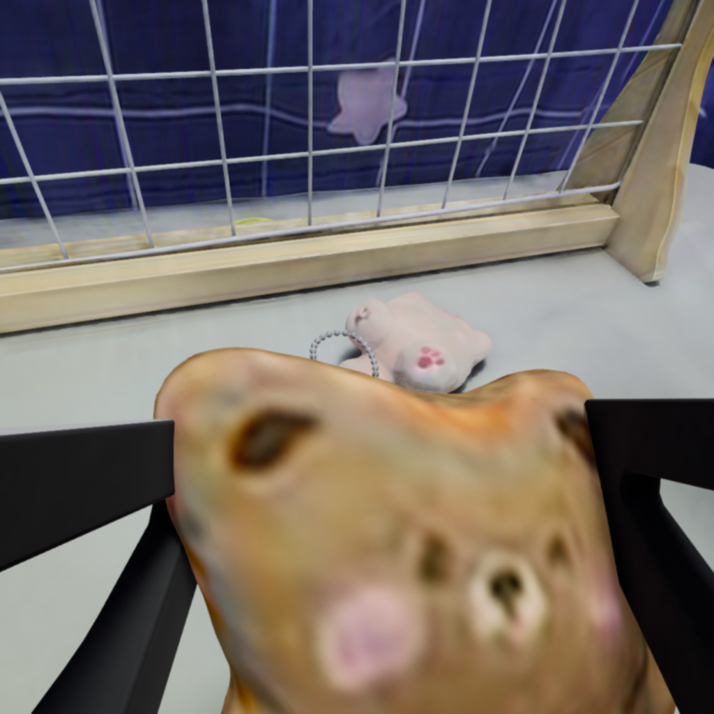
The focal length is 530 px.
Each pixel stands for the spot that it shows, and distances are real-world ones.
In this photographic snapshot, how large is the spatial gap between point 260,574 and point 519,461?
0.037 m

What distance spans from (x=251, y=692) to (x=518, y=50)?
1.568 ft

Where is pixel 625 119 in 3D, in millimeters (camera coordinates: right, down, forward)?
(199, -176, 395)

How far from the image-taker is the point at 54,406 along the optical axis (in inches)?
11.00

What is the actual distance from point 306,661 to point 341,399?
0.032 metres

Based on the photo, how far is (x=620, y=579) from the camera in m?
0.075

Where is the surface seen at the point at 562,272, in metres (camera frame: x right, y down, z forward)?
(0.158, -0.064, 0.408)

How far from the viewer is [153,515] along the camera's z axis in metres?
0.076

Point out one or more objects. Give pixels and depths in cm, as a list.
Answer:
- white wire grid rack [637,195]: 39.7 cm

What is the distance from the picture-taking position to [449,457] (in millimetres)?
70

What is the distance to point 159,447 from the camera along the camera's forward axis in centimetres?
6.4

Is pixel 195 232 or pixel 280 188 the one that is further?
pixel 280 188

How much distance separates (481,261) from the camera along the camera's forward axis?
40.2 centimetres

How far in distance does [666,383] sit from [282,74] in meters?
0.333

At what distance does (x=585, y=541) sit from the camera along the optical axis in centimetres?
7.2

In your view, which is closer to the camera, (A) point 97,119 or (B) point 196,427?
(B) point 196,427

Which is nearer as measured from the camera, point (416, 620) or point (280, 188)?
point (416, 620)

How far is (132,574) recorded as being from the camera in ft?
0.228
